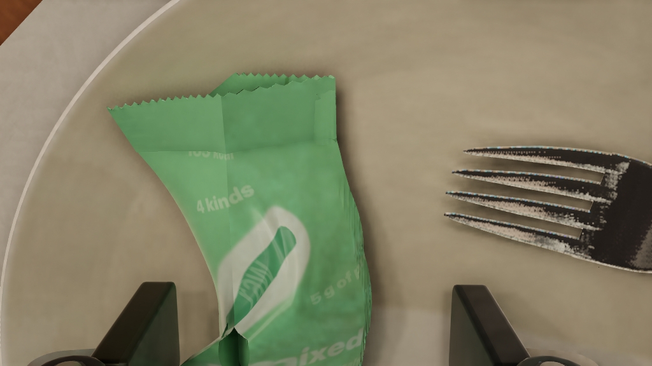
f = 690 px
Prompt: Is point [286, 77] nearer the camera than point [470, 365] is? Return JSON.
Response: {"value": false}

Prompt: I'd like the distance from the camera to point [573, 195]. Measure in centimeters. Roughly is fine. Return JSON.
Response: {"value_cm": 16}

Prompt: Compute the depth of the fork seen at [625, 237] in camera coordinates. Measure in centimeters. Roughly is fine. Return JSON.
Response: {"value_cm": 16}

